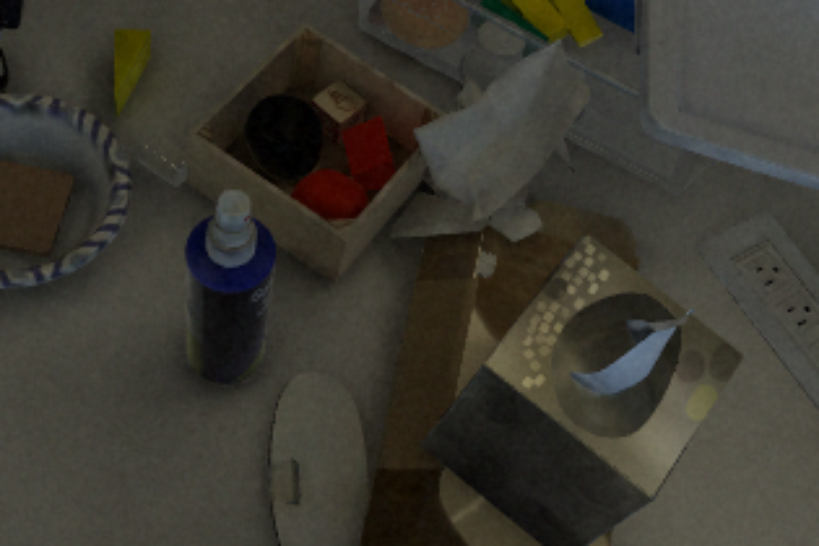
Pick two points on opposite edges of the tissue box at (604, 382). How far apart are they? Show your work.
Real size ≈ 16.6 cm
Edge pixels: (503, 514), (670, 297)
Size in pixels = sqrt((670 - 503)^2 + (514 - 297)^2) = 274 px
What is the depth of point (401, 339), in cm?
80.2
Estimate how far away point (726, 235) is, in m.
0.904
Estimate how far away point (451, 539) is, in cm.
68.0
